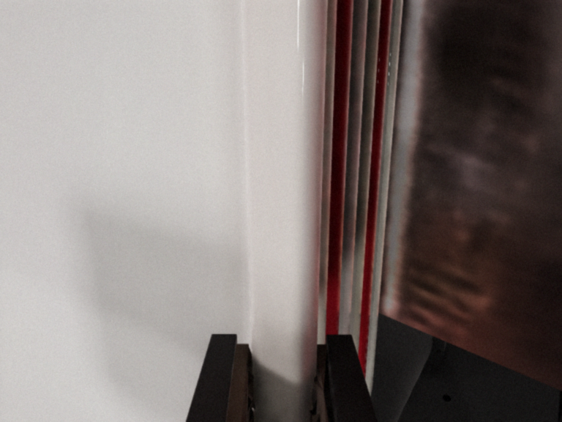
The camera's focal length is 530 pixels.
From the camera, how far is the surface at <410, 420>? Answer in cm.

around 86.0 cm

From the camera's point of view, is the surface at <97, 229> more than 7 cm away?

yes

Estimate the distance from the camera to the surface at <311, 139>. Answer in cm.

around 6.5 cm

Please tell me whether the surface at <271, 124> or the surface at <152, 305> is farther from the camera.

the surface at <152, 305>

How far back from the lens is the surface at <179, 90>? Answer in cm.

around 9.5 cm

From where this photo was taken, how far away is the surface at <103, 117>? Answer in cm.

around 10.7 cm

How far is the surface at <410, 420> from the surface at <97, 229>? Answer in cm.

around 84.9 cm

